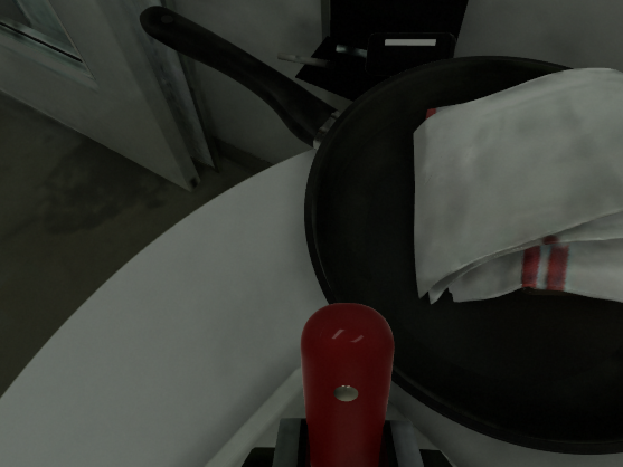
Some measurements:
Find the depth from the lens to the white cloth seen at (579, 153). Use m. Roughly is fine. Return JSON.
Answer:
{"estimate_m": 0.28}
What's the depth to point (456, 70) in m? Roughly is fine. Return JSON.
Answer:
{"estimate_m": 0.39}
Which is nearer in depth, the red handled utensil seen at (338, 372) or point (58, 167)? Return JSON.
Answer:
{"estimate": "red handled utensil seen at (338, 372)"}
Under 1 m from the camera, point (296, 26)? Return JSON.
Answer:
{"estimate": true}
